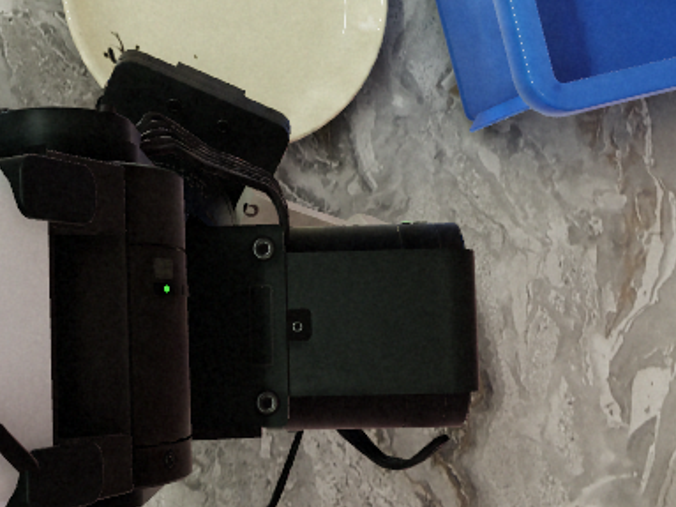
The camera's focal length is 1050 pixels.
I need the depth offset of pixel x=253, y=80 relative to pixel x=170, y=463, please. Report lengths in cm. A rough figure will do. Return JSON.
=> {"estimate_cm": 28}
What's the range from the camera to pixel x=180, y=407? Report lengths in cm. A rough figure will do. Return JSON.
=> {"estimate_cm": 22}
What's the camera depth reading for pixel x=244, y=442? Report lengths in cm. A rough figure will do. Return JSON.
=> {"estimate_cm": 48}
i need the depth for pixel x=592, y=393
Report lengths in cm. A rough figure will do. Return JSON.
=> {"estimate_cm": 53}
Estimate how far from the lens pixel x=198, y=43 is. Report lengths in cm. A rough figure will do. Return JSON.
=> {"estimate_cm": 49}
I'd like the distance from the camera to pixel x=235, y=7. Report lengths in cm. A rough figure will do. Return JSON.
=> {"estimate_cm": 49}
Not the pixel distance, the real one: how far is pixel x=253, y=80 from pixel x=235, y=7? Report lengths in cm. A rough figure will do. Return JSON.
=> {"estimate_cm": 4}
